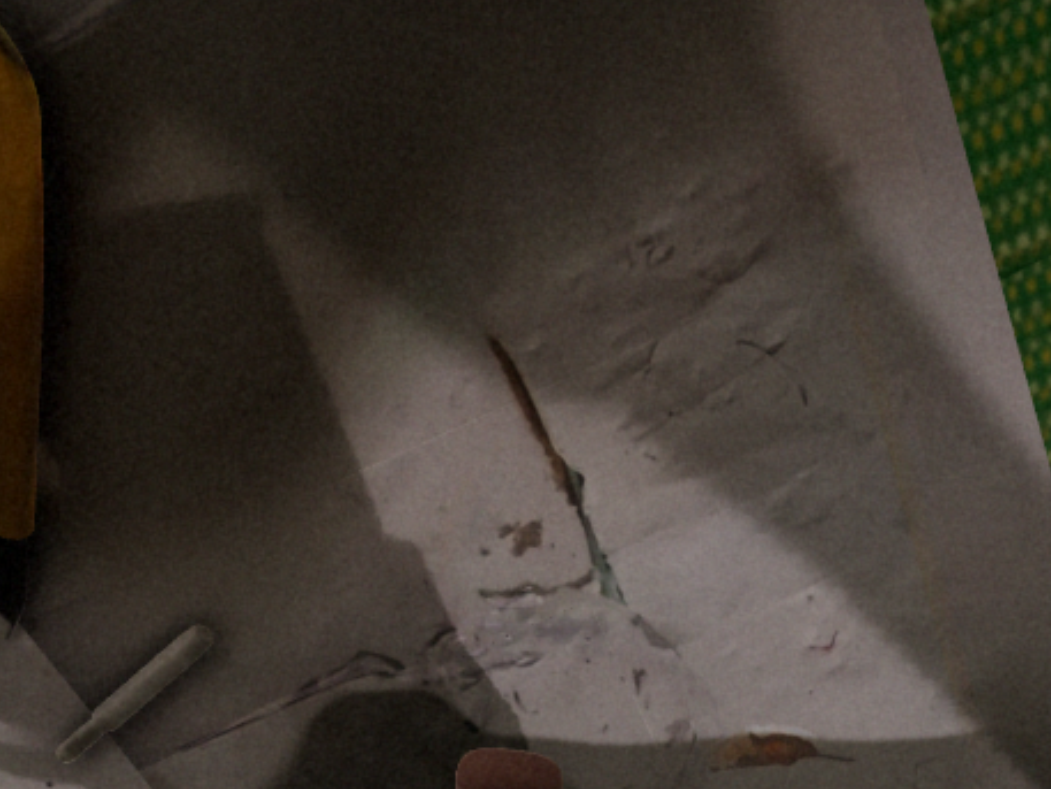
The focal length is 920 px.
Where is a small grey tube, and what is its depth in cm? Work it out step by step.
Position in the image: (134, 688)
Endpoints: (59, 758), (209, 629)
Size in the image = √((209 − 59)² + (758 − 629)²) = 198 px
Real size ≈ 6.1 cm
Distance = focal length × real size / size in the image = 920 × 6.1 / 198 = 28.3 cm
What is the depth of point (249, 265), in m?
0.245
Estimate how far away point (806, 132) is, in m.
0.249
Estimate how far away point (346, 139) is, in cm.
23.8
